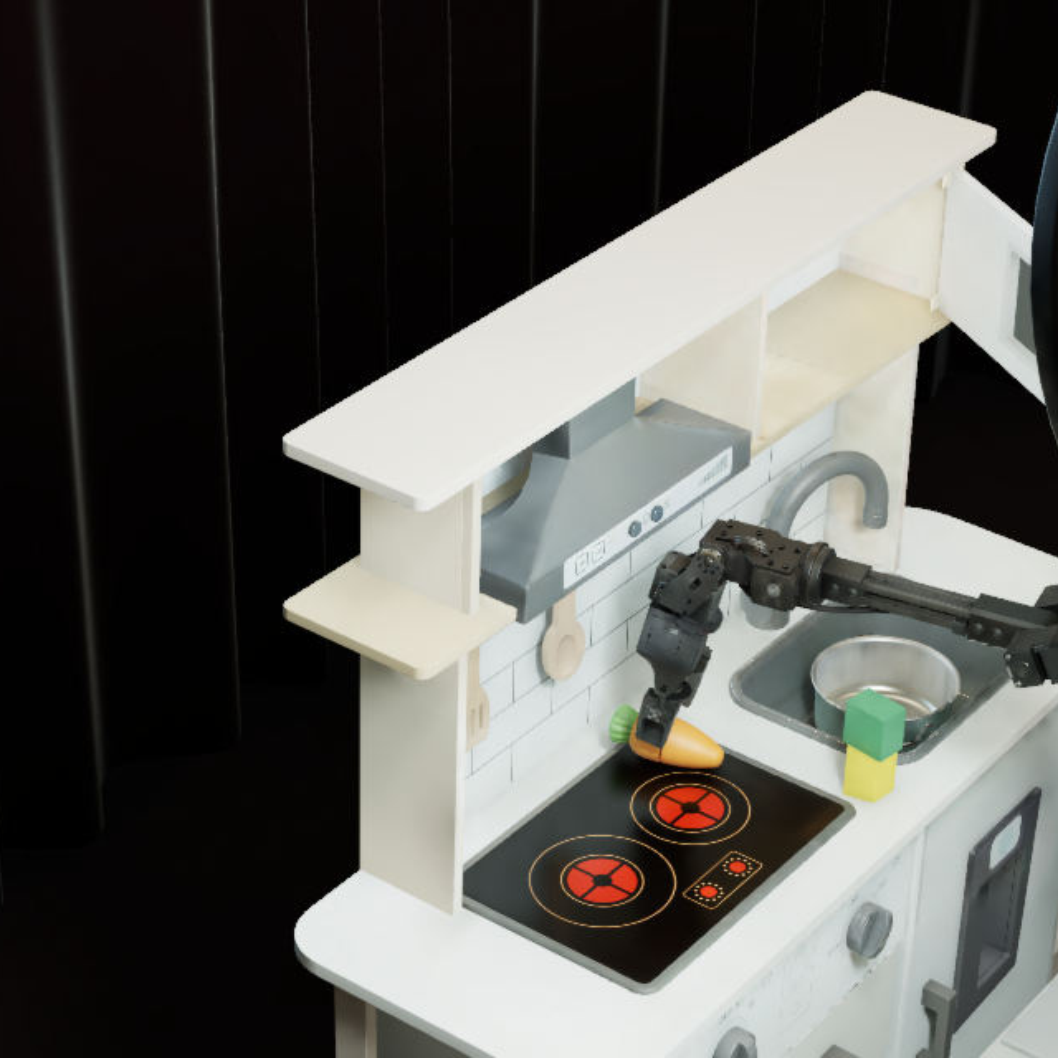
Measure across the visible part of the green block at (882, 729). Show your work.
Actual size: about 4.9 cm
Endpoints: (846, 709), (902, 740)
Size in the image = sqrt((902 - 846)^2 + (740 - 709)^2) = 64 px
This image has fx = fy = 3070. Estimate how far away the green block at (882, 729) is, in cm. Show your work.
Distance = focal length * actual size / size in the image = 3070 * 4.9 / 64 = 235.0 cm
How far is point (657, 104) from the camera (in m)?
3.510
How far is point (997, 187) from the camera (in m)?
3.913
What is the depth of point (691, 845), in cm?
229.1
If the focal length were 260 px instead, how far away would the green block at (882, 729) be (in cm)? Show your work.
Distance = focal length * actual size / size in the image = 260 * 4.9 / 64 = 19.9 cm
